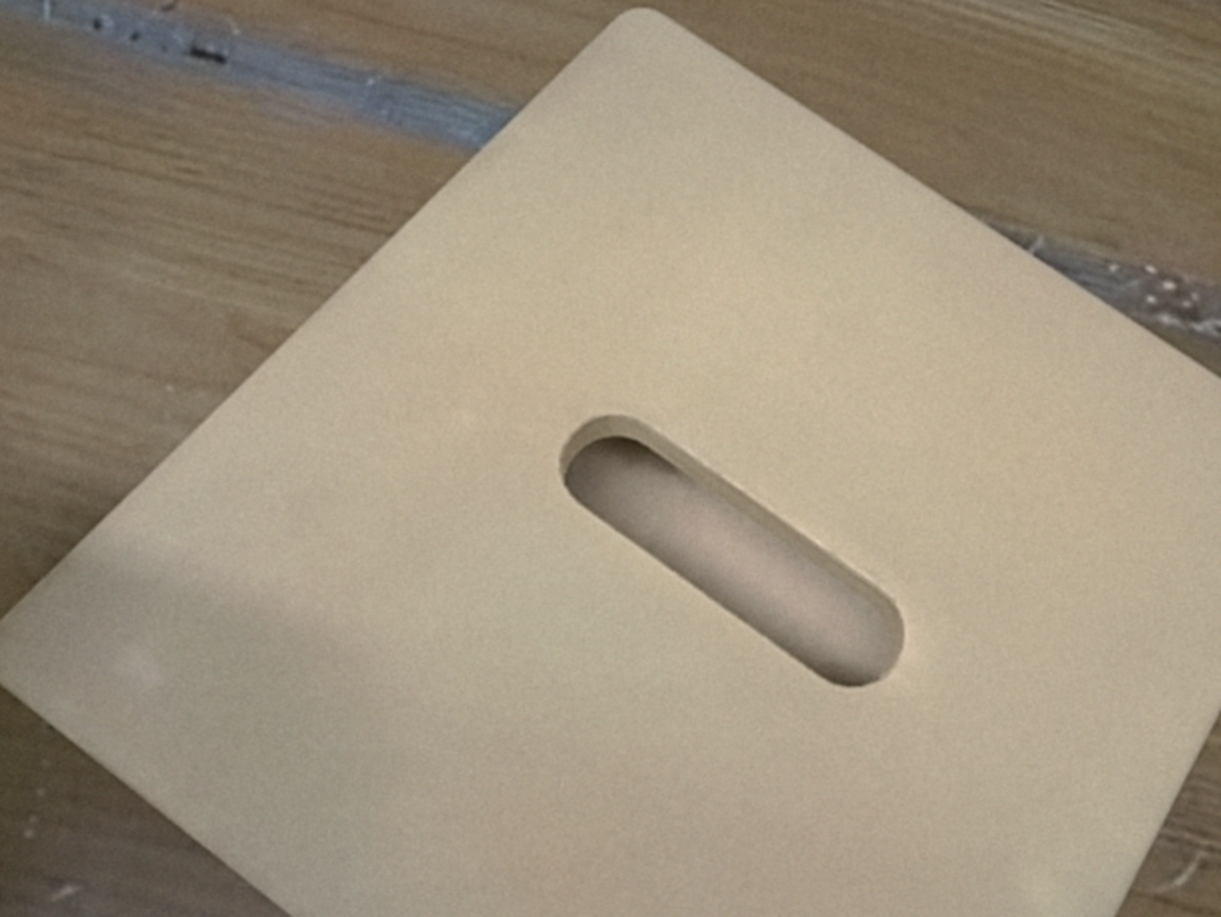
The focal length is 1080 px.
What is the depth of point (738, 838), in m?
0.149
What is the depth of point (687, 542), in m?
0.215
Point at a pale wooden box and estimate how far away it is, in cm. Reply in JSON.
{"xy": [1092, 510], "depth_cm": 17.2}
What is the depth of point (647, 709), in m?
0.154
